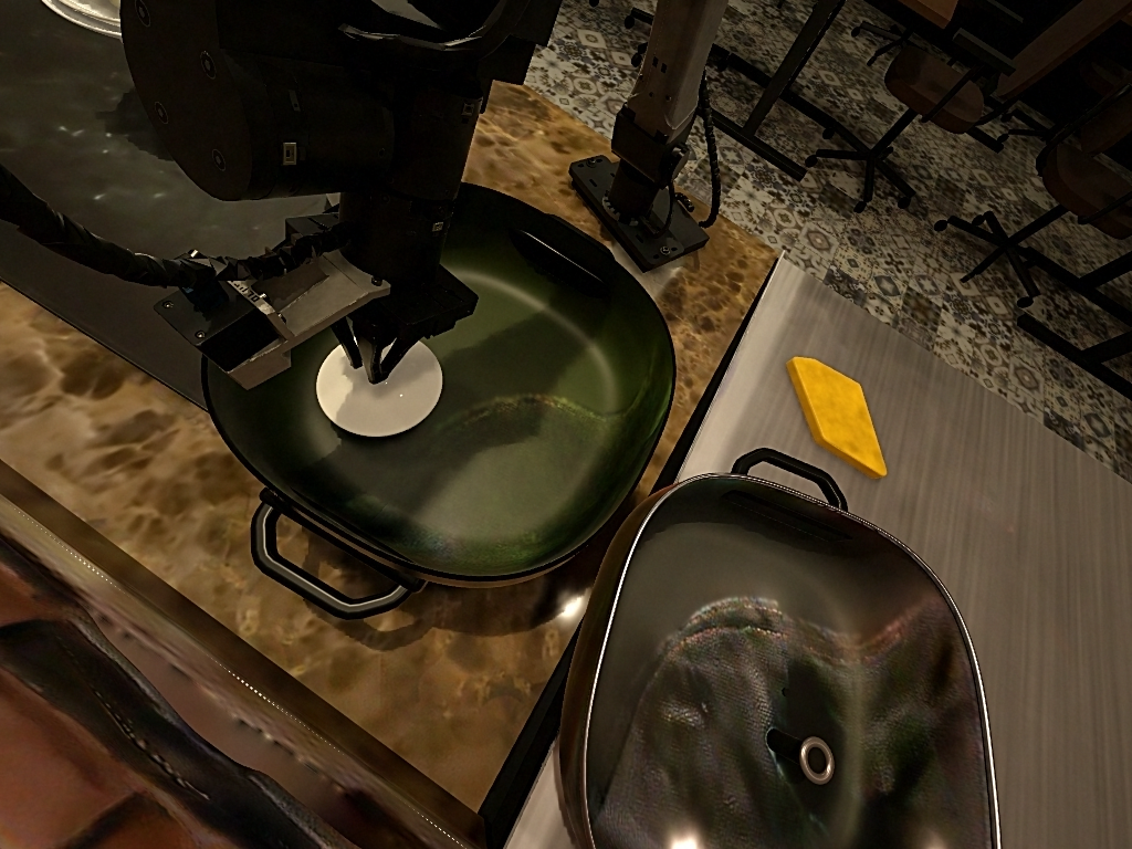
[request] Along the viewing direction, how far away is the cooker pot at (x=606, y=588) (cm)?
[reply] Its depth is about 30.8 centimeters.
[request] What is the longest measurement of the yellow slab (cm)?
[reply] Probably 16.1 centimeters.
